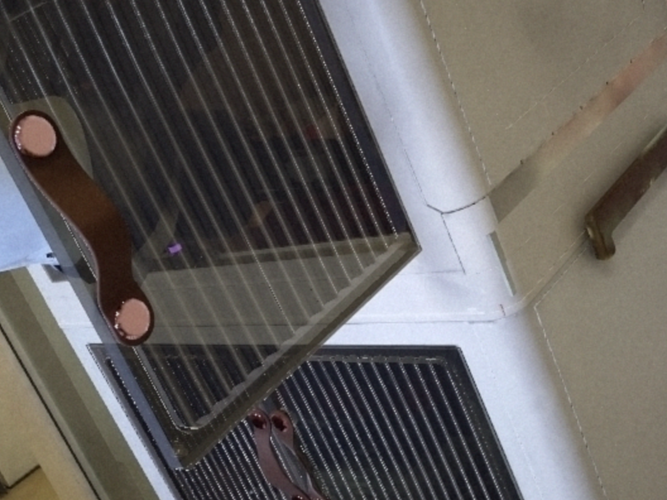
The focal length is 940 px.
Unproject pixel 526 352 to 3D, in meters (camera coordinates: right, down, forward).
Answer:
(0.101, 0.054, 0.491)

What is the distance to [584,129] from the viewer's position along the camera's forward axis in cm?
53.9

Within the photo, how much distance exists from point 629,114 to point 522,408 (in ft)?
0.666

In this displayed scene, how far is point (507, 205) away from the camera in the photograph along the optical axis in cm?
47.8

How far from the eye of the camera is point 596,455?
1.726 feet

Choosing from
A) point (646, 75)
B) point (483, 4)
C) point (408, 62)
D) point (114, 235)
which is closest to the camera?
point (114, 235)

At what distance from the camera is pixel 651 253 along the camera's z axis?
0.590 m

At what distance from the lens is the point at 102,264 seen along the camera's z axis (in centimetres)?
33.4

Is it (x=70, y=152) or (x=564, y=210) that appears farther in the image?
(x=564, y=210)

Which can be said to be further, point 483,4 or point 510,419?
point 510,419

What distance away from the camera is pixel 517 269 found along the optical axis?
1.578 ft

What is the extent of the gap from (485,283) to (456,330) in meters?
0.040

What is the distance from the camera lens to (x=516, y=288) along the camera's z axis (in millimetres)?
480

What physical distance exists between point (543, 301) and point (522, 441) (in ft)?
0.269

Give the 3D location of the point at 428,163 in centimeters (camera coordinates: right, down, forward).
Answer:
(4.7, -4.2, 45.9)

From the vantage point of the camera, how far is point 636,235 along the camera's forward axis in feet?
1.888

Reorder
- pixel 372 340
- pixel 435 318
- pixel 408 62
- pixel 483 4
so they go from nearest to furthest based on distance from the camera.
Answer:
pixel 408 62 < pixel 483 4 < pixel 435 318 < pixel 372 340

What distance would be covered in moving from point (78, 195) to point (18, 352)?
163.1cm

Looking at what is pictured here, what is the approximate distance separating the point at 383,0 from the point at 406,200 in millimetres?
102

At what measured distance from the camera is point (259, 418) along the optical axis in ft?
2.200

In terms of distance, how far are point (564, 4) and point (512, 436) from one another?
0.246 metres

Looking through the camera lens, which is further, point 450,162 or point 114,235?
point 450,162

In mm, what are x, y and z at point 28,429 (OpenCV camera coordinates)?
(-648, 382, 1982)
